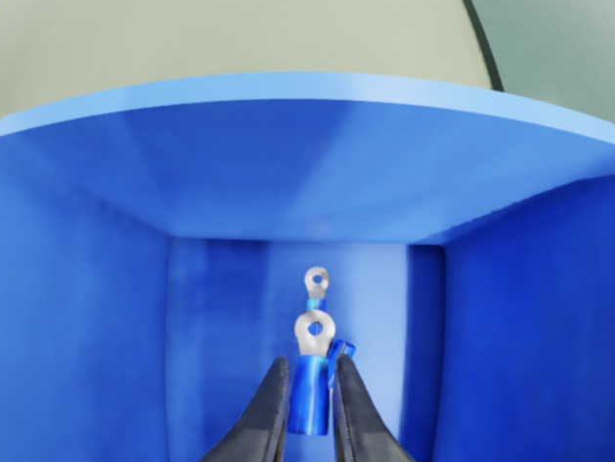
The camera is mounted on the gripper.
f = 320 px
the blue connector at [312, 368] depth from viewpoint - 91 millimeters
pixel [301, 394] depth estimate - 86 millimeters
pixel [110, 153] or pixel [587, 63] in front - pixel [110, 153]
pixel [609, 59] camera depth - 214 millimeters
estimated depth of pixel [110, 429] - 106 millimeters
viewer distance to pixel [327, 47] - 228 millimeters
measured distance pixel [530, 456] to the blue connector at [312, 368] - 86 millimeters
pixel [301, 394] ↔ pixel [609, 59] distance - 446 millimeters
